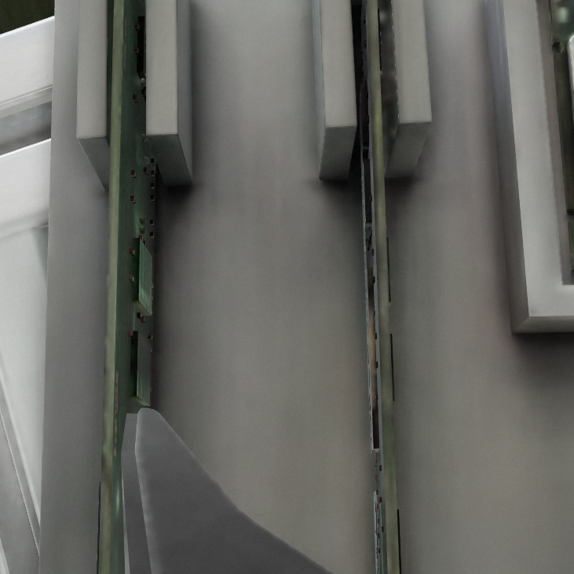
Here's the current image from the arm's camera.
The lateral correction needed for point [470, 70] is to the right.
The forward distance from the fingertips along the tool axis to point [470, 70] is 8.9cm.
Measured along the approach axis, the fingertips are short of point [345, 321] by 5.6cm.
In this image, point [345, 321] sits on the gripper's right.
